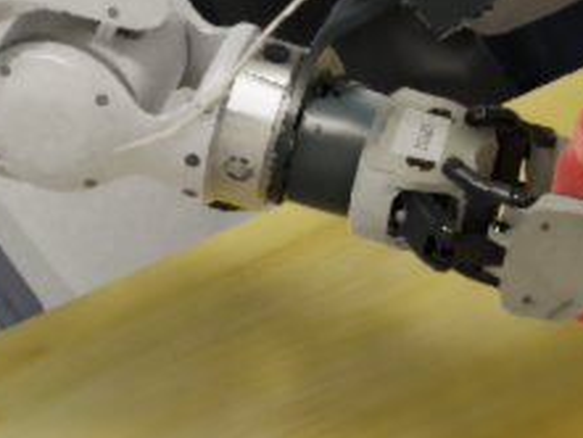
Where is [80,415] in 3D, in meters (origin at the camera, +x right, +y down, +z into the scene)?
(-0.102, 0.095, 1.406)

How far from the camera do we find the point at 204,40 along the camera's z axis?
51.24 inches

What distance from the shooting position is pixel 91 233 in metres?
1.855

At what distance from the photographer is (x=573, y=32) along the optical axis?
2022mm

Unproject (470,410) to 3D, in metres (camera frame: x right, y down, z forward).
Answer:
(0.086, 0.092, 1.388)

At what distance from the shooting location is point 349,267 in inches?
56.89

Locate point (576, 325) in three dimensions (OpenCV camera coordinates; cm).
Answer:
(14.0, 5.2, 141.2)

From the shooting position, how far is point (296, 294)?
56.62 inches

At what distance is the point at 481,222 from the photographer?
1.230 meters

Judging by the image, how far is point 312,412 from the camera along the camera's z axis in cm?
139.5

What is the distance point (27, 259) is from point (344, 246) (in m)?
0.475

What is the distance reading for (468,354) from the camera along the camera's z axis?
55.42 inches

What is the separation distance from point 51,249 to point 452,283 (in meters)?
0.489

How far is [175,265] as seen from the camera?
1455 mm
